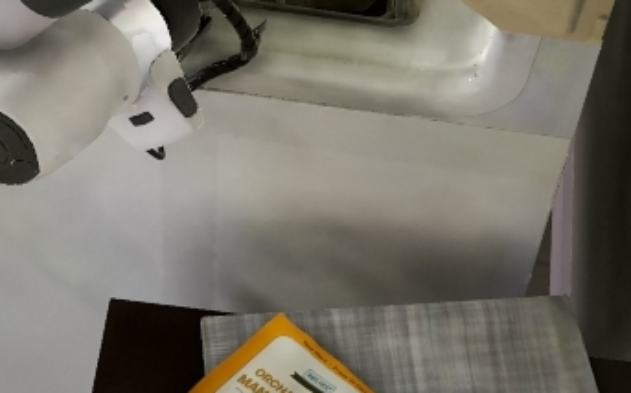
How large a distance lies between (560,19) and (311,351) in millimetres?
348

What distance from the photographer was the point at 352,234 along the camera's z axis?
1641 millimetres

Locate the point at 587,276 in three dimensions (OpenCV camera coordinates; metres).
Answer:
(0.340, 0.100, 2.278)

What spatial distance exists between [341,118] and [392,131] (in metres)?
0.044

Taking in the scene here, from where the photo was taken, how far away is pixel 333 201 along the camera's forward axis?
1603mm

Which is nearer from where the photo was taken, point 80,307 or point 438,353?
point 438,353

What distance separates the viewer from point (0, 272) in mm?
1765

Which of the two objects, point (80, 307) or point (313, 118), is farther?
point (80, 307)

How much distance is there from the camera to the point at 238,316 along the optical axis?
1528 mm

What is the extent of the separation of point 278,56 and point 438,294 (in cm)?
34.3

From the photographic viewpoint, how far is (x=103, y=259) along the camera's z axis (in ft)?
5.658

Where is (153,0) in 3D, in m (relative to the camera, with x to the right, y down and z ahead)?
(-0.119, -0.144, 1.332)

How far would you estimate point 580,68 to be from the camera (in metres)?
1.419

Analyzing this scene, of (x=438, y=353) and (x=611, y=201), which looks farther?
(x=611, y=201)

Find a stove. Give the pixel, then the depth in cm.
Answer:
[405,4], 152.7 cm

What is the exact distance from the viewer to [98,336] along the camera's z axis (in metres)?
1.843

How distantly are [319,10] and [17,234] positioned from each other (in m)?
0.391

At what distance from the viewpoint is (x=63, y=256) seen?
5.668 ft
